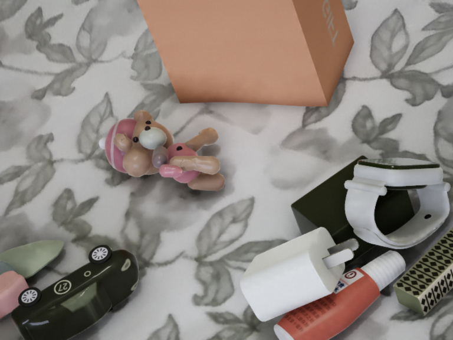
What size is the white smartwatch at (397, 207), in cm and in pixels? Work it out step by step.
Actual size ≈ 4.8 cm
Edges: (397, 158), (397, 248)
Size in the image = 248 - 158 = 90 px
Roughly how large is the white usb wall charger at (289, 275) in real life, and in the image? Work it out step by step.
Actual size ≈ 6.4 cm
Edges: (244, 296), (359, 245)
Size in the image = √((359 - 244)² + (296 - 245)²) = 126 px
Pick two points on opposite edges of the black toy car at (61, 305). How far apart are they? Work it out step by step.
Actual size ≈ 7.6 cm
Edges: (18, 331), (137, 260)
Size in the image = √((137 - 18)² + (331 - 260)²) = 139 px
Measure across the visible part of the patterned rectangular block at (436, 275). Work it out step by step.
Actual size ≈ 2.2 cm
Edges: (420, 258), (450, 289)
Size in the image = √((450 - 420)² + (289 - 258)²) = 43 px
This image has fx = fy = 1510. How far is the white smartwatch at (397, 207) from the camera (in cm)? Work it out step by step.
Depth = focal length · actual size / size in the image = 1510 · 4.8 / 90 = 80.5 cm
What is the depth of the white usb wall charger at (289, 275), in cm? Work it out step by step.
Depth = focal length · actual size / size in the image = 1510 · 6.4 / 126 = 76.7 cm
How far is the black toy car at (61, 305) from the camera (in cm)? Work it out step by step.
Depth = focal length · actual size / size in the image = 1510 · 7.6 / 139 = 82.6 cm
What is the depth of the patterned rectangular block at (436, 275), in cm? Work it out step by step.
Depth = focal length · actual size / size in the image = 1510 · 2.2 / 43 = 77.3 cm
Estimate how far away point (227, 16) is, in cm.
88.9
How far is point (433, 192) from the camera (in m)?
0.81
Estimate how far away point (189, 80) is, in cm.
93.9
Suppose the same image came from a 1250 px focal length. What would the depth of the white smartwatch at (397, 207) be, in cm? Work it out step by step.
Depth = focal length · actual size / size in the image = 1250 · 4.8 / 90 = 66.7 cm
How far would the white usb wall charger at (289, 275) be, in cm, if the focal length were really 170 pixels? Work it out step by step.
Depth = focal length · actual size / size in the image = 170 · 6.4 / 126 = 8.6 cm
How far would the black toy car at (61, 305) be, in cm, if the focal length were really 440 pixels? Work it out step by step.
Depth = focal length · actual size / size in the image = 440 · 7.6 / 139 = 24.1 cm
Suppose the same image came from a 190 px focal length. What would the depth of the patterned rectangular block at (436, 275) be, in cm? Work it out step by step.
Depth = focal length · actual size / size in the image = 190 · 2.2 / 43 = 9.7 cm
